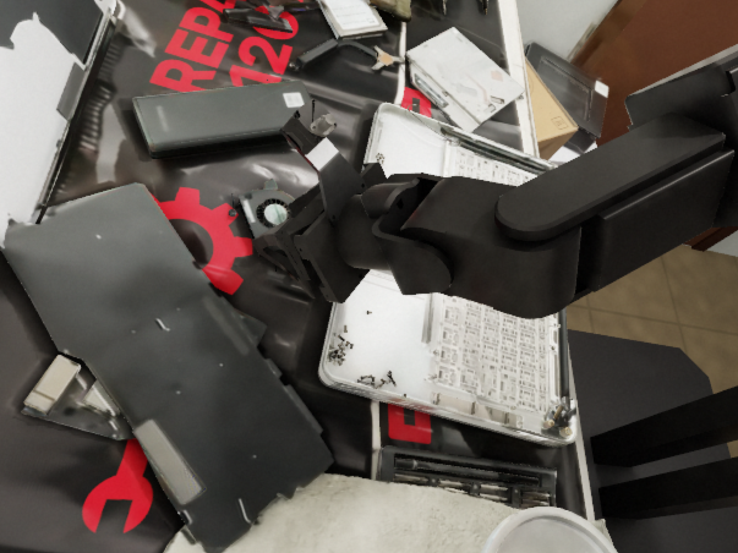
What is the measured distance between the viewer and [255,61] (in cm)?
60.7

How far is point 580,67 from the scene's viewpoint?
1.21 metres

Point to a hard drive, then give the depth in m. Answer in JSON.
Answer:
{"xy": [344, 22], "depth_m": 0.666}

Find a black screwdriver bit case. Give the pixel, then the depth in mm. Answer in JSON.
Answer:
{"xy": [526, 474], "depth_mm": 469}

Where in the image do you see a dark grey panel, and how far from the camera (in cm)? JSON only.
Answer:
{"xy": [217, 389], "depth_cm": 41.8}

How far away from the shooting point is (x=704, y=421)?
854 millimetres

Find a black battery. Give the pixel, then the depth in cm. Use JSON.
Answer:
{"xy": [159, 118], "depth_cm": 51.6}

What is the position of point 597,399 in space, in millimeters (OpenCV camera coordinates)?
(465, 251, 1141)

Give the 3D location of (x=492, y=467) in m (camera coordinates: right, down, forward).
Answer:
(0.102, 0.159, 0.462)

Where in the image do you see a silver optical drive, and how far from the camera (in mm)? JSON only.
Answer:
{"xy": [447, 60], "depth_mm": 692}

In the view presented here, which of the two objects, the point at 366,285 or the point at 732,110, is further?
the point at 366,285

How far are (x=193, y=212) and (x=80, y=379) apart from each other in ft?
0.57

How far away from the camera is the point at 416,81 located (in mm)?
663

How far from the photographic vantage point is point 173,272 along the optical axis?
0.45 metres

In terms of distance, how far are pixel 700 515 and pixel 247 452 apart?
1.05 metres

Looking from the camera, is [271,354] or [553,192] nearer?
[553,192]

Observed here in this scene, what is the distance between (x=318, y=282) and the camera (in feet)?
1.46

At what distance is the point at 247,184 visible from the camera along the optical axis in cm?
53.1

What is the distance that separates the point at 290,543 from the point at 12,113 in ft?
1.29

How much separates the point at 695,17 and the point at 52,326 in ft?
4.09

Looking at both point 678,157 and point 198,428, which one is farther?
point 198,428

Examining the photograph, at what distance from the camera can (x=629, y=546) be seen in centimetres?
101.1
